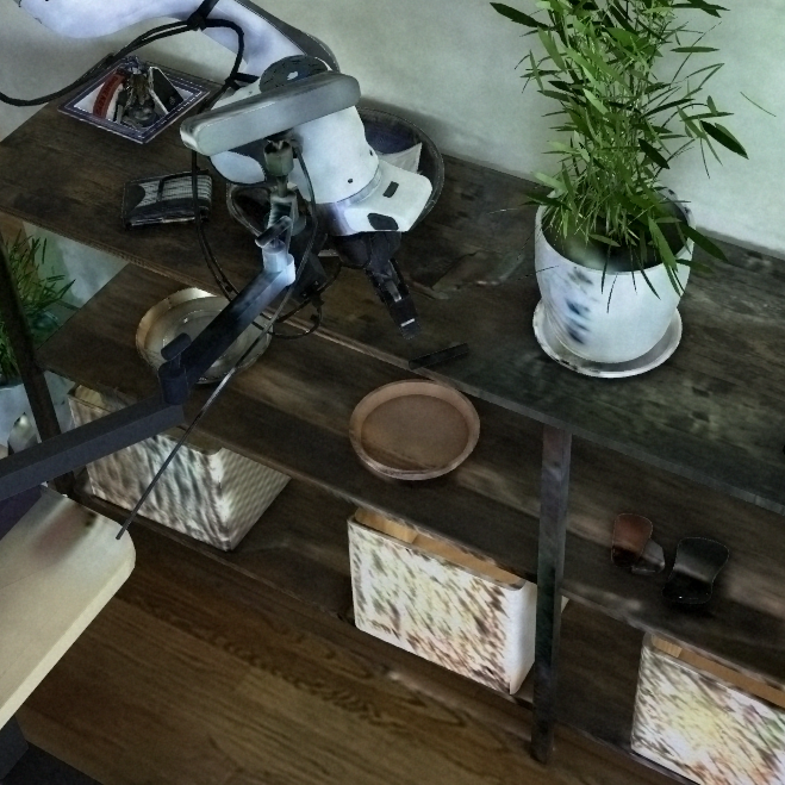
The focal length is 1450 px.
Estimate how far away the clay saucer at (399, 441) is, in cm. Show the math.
Real size ≈ 18.0 cm
Edges: (349, 429), (479, 429)
Apparent size = 479 - 349 = 130 px
Distance = focal length · real size / apparent size = 1450 · 18.0 / 130 = 200.8 cm
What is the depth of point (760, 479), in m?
1.497
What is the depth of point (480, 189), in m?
1.866
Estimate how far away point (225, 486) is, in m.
2.167
